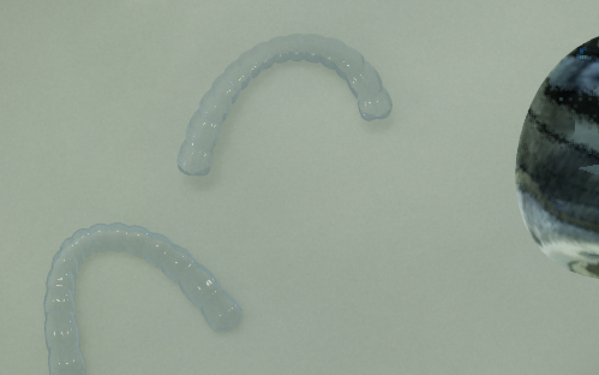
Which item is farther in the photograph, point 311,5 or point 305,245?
point 311,5

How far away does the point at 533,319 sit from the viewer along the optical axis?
15.56 inches

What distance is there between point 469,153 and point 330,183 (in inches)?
1.71

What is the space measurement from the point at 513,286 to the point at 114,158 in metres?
0.126

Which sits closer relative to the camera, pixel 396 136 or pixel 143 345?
pixel 143 345

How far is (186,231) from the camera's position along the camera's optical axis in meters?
0.413

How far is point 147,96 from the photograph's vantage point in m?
0.428

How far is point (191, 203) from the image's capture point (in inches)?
16.39

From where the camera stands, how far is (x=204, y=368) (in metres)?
0.393

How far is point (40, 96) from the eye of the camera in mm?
422

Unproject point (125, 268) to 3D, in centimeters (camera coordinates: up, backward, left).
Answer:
(-2.4, -40.6, 5.1)

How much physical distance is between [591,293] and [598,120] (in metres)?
0.223

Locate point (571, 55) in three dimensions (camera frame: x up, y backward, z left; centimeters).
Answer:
(1.9, -19.5, -3.8)

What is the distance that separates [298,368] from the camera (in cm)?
39.3

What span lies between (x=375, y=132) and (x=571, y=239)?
24.8 centimetres

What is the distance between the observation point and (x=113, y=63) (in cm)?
42.9
